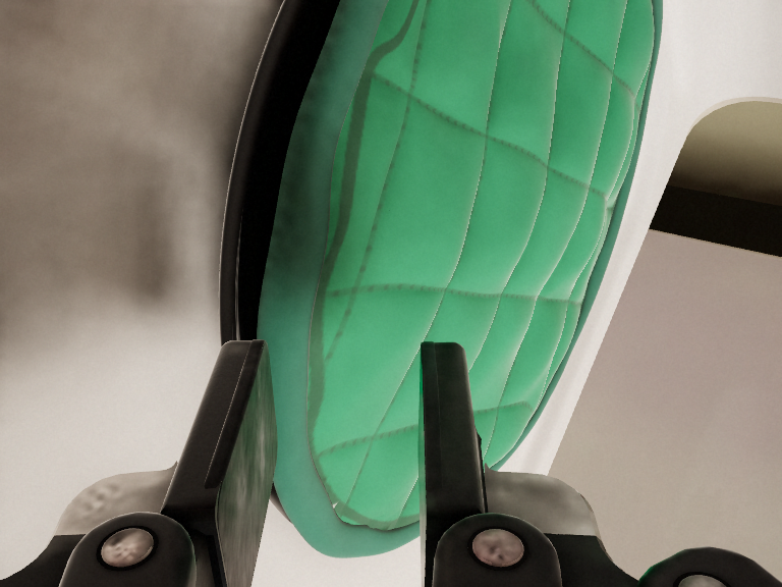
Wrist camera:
quick check: point x=192, y=291 left or right of the tool tip
A: left B: right
Answer: A
quick check: point x=527, y=151 left or right of the tool tip
A: right B: left
Answer: A
quick check: point x=165, y=386 left or right of the tool tip
A: left B: right
Answer: A
Is point x=192, y=291 beyond where the jaws end up after a 5 centimeters advance along their pointing direction?
A: Yes B: No
Answer: B
Would a 4 centimeters advance of the TCP along its approach vector fall short of point x=165, y=386?
A: Yes B: No
Answer: B
